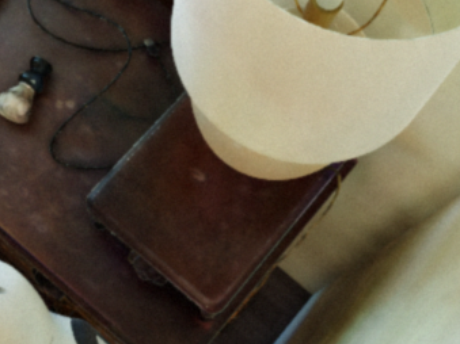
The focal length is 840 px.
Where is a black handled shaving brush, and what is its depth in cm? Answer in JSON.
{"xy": [11, 106], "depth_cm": 125.5}
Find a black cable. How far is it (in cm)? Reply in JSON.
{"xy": [154, 49], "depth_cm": 134.3}
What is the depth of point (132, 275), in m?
1.25
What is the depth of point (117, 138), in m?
1.31
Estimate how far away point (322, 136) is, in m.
0.80
